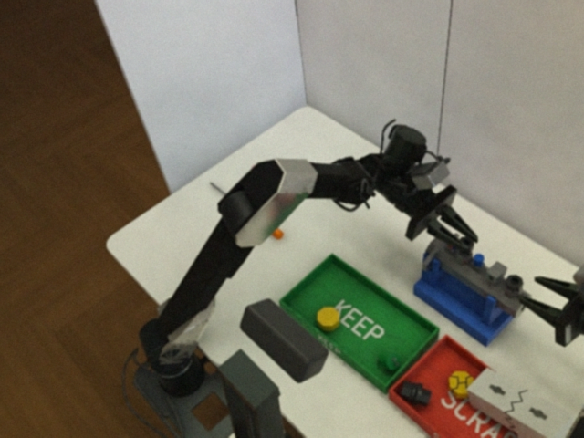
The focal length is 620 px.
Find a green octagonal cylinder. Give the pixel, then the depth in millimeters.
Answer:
(391, 360), 1016 millimeters

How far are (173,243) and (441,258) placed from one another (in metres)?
0.55

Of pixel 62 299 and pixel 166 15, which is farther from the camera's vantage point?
pixel 62 299

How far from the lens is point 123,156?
8.577 feet

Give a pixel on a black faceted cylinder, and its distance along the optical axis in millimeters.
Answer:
[410,391], 973 millimeters

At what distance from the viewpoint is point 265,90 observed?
1415 millimetres

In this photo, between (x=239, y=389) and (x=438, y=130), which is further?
(x=438, y=130)

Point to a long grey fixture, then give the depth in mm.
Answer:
(478, 279), 1008 mm

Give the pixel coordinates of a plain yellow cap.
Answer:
(327, 321)

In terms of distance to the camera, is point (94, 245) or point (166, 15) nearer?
point (166, 15)

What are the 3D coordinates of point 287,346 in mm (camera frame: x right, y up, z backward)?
(-4, -126, -611)

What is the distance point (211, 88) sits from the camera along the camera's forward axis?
1311mm

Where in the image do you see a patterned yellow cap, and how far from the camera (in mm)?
(457, 386), 981 mm

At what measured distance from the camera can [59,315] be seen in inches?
83.27

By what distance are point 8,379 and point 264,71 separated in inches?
52.57

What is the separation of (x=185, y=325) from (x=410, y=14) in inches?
26.27

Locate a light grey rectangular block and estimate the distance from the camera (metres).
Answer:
(491,391), 0.946 metres

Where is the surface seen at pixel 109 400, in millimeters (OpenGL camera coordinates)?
(-559, -556, -1889)

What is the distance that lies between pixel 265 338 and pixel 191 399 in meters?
0.60

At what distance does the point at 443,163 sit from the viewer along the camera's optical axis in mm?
951

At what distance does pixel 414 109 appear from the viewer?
4.038ft

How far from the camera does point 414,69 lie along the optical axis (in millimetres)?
1164

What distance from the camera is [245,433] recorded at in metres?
0.78
